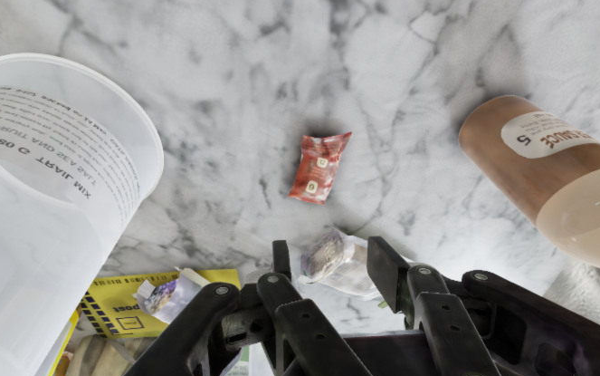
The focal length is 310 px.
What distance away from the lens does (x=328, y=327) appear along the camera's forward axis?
8.3cm

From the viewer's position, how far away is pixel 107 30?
6.31 inches

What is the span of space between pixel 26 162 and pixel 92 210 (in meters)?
0.031

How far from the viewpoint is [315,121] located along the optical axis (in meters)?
0.208

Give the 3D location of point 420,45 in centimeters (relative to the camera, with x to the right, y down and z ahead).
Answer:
(7.0, -8.3, 18.5)

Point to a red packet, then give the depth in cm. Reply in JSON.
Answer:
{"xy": [318, 161], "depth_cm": 21.4}

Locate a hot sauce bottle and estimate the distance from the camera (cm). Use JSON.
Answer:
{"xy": [566, 197], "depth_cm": 14.9}

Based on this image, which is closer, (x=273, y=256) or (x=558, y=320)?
(x=558, y=320)

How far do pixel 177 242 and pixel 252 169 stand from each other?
0.101 meters

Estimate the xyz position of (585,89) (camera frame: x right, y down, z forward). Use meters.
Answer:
(0.188, -0.065, 0.215)

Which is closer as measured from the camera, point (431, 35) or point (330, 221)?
point (431, 35)

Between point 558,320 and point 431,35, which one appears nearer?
point 558,320

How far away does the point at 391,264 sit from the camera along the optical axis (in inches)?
5.36

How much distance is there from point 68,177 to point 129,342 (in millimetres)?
310

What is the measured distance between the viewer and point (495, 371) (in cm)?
7.1

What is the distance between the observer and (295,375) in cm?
7.7

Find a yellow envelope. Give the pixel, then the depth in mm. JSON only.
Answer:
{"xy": [96, 321], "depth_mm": 325}

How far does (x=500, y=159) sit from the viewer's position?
0.185m

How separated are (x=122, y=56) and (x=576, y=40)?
0.871 ft

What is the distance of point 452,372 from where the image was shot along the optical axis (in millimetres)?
70
